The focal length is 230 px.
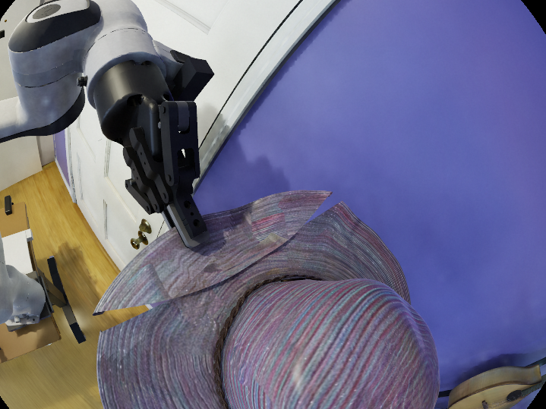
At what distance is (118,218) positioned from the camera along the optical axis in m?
0.915

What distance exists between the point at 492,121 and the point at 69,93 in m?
0.553

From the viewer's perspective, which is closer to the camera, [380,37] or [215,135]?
[380,37]

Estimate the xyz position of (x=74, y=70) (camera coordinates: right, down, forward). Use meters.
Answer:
(-0.216, -0.149, 0.146)

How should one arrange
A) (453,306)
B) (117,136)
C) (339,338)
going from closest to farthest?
(339,338)
(117,136)
(453,306)

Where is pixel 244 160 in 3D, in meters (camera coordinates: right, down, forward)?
(-0.055, -0.085, 0.426)

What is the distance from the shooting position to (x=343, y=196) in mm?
365

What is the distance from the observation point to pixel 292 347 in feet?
0.318

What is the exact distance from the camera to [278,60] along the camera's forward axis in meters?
0.293

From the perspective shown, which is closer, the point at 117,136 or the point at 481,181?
the point at 117,136

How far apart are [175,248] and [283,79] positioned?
29.8 centimetres

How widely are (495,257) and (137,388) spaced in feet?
1.700

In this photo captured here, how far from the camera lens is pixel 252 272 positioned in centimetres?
18.3

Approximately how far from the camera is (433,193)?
28.7cm

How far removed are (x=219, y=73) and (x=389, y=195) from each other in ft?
1.198

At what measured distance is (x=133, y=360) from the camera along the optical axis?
98 mm

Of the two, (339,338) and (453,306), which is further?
(453,306)

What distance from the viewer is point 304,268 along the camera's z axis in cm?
20.7

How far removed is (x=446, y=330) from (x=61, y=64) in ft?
2.633

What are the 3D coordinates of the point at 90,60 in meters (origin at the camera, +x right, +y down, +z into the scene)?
(-0.170, -0.137, 0.131)

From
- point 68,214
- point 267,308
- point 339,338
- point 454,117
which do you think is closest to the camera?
point 339,338

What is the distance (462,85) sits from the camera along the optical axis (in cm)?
20.0

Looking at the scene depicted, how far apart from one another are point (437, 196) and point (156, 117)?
14.71 inches
